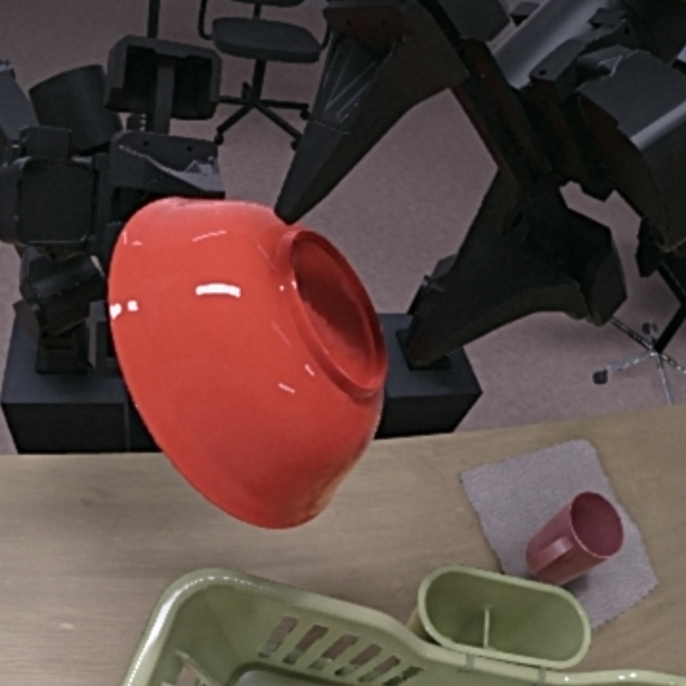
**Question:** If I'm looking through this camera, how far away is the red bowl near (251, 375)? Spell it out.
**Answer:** seventeen centimetres

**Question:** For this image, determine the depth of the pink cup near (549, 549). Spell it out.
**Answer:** fifty centimetres

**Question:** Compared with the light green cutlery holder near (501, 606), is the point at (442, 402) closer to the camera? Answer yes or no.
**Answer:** no

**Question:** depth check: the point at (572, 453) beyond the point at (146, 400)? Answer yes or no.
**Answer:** yes

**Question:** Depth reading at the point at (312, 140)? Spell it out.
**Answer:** eighteen centimetres

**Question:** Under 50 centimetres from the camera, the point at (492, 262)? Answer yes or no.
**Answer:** yes

